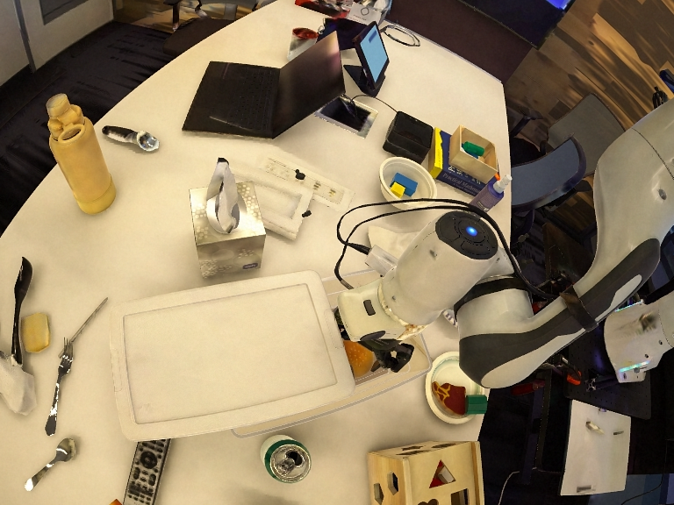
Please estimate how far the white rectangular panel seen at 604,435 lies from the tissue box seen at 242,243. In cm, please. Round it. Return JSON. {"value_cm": 85}
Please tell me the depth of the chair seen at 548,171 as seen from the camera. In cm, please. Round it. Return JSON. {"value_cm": 124}
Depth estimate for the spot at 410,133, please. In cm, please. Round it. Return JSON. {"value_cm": 84}
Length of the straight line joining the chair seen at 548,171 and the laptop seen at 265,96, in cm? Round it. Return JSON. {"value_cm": 122}
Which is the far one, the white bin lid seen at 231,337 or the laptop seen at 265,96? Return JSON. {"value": "laptop"}
